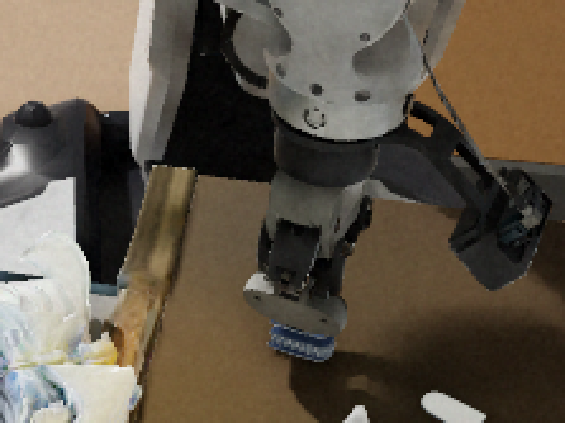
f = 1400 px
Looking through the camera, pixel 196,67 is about 54 inches away.
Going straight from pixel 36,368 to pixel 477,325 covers 12 inches.
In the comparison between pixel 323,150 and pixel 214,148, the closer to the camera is pixel 323,150.
